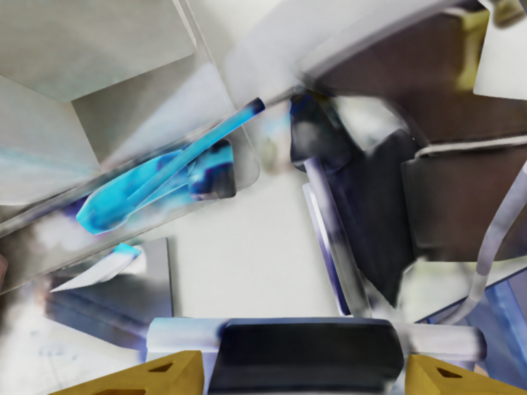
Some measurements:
(1) Tell me the sideways offset of the white paper slip at (106,267) relative to the end effector. Answer in a sentence.
Solution: In the left-right direction, the white paper slip at (106,267) is displaced from the claw by 4.4 inches left.
(2) Determine whether the gripper is lined up with the bright blue utensil at (120,200) to a tolerance of 1.7 inches. (yes/no)
Solution: No
(3) Robot, how far forward along the tool axis is the white paper slip at (106,267) from your fingertips? Answer in a sentence.
Solution: The axial distance from the jaws to the white paper slip at (106,267) is 3.1 inches.
(4) Please estimate how far the bright blue utensil at (120,200) lies ahead of the gripper tips along its pointing axis. Answer in a sentence.
Solution: Along the tool axis, the bright blue utensil at (120,200) sits beyond the tool tip by 3.0 inches.
